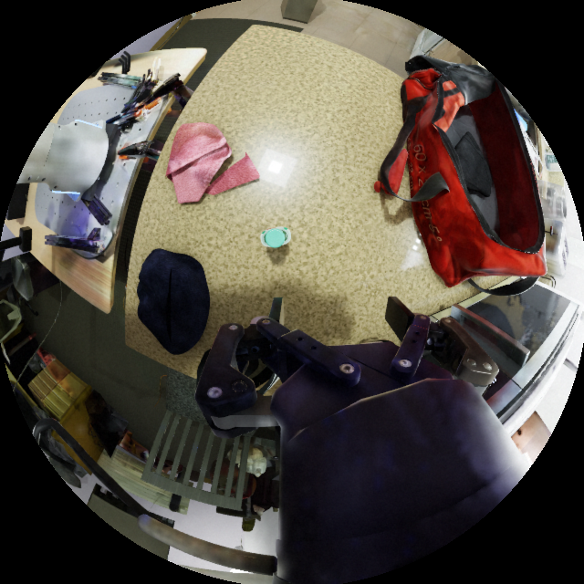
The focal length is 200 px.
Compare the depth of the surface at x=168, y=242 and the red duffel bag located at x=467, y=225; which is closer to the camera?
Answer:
The red duffel bag located at x=467, y=225
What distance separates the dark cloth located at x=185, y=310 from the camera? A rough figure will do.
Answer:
Approx. 13 inches
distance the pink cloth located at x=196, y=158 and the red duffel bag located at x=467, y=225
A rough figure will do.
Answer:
Approx. 17 inches
